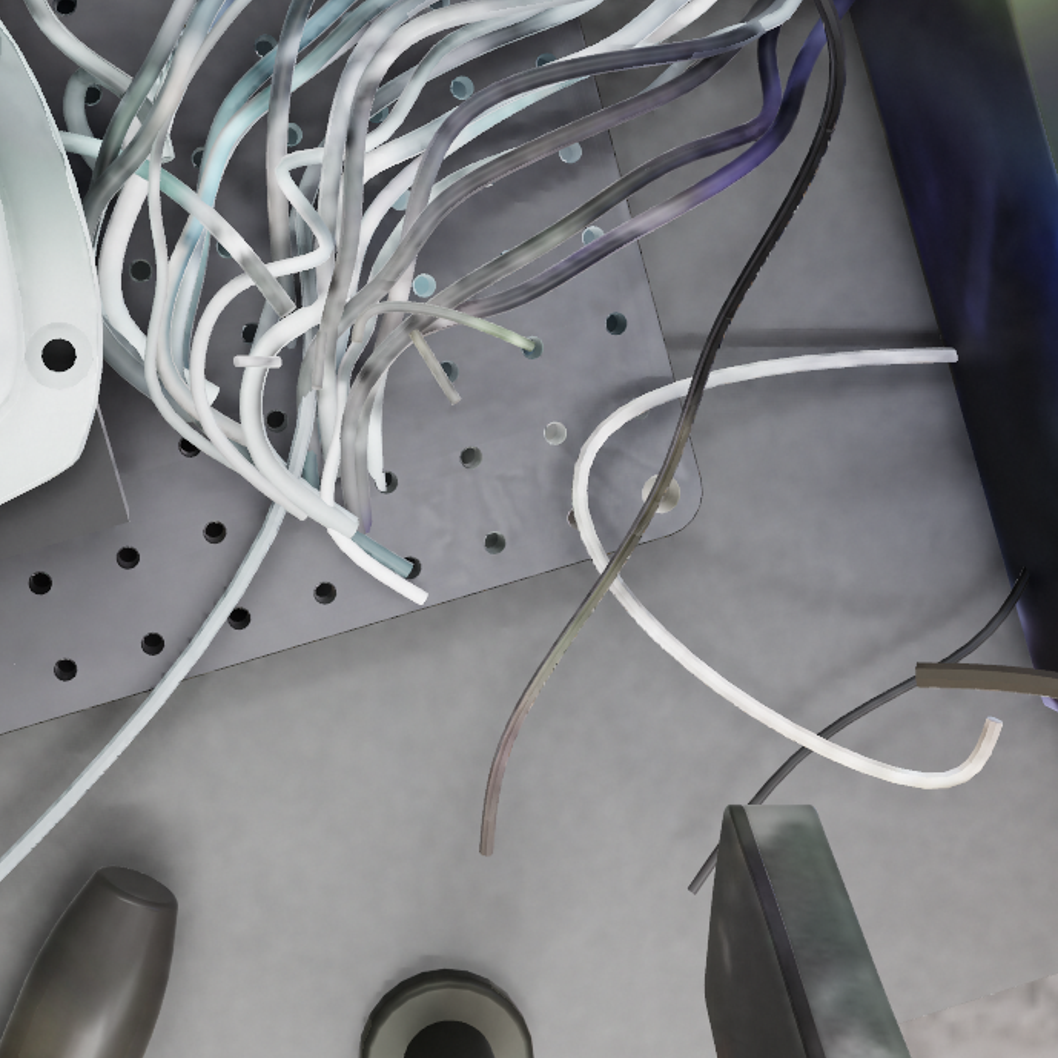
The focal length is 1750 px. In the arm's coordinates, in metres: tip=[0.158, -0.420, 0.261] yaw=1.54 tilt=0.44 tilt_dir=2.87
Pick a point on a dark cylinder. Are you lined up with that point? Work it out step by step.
Dark cylinder: pixel (106, 1018)
Where the gripper would land: (182, 461)
Offset right in the image ≈ -0.021 m
Offset up in the image ≈ -0.149 m
Image right, in the arm's axes = (cos(yaw), sin(yaw)) = (cos(1.54), sin(1.54)) = (0.031, 1.000)
Image up, in the arm's axes = (-sin(yaw), cos(yaw)) = (-1.000, 0.031)
Move = offset right · image right + offset up · image up = -0.021 · (0.031, 1.000) + (-0.149) · (-1.000, 0.031) = (0.148, -0.026) m
New position = tip + move = (0.158, -0.420) + (0.148, -0.026) = (0.306, -0.446) m
Length of the move = √(0.148² + (-0.026)²) = 0.150 m
Lined up (within 0.02 m)? 0.150 ≥ 0.02, so no
